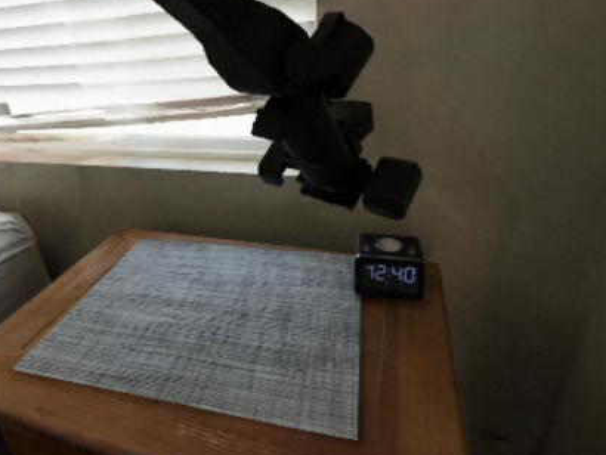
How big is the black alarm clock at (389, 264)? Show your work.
Actual size: about 9.7 cm
Edge pixels: (388, 298), (391, 235)
Apparent size = sqrt((391 - 388)^2 + (298 - 235)^2) = 63 px
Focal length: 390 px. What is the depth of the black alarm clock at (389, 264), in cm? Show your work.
Distance = focal length * actual size / apparent size = 390 * 9.7 / 63 = 60.0 cm
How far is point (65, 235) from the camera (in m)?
1.072
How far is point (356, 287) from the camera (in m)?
0.588
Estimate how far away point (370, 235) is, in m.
0.630
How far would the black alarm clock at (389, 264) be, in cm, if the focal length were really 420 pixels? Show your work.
Distance = focal length * actual size / apparent size = 420 * 9.7 / 63 = 64.7 cm
